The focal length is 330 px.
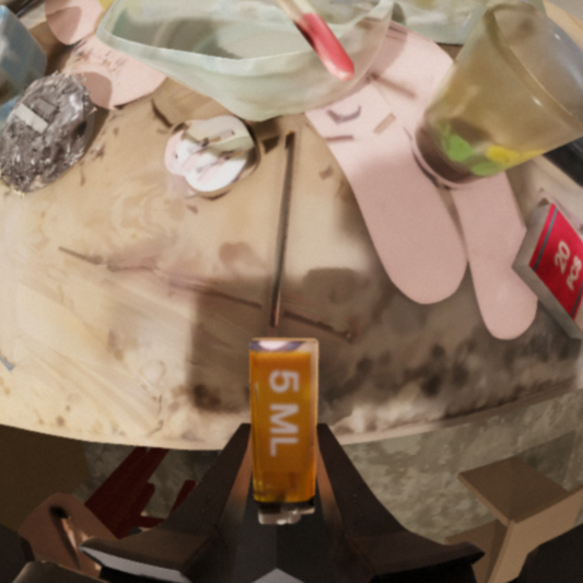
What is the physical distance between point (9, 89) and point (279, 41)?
196 mm

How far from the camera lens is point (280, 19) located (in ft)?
0.550

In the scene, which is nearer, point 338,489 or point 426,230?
point 338,489

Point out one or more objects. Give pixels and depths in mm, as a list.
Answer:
- blue tub [4,76]: 125 mm
- small red box [568,259]: 166 mm
- drinking glass [517,71]: 78 mm
- small orange rectangular block [272,397]: 116 mm
- pink insole [392,176]: 178 mm

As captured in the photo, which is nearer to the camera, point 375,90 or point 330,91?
point 330,91

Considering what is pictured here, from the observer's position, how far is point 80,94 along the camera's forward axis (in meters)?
0.148

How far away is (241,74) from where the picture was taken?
0.318ft

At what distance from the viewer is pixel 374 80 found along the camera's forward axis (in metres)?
0.180

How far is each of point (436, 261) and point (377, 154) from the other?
7.3 centimetres

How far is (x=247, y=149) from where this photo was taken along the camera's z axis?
17.1cm

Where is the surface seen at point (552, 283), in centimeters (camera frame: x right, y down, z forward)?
(17.0, -0.5, 16.4)

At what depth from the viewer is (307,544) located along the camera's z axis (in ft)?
0.767

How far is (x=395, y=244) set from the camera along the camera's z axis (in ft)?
0.585

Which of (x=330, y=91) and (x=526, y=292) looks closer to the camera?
(x=330, y=91)

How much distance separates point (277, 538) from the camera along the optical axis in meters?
0.214

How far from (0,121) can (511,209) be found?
1.207ft

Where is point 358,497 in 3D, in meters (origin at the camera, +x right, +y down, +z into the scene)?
(0.020, 0.061, 0.082)

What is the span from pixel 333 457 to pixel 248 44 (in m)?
0.237
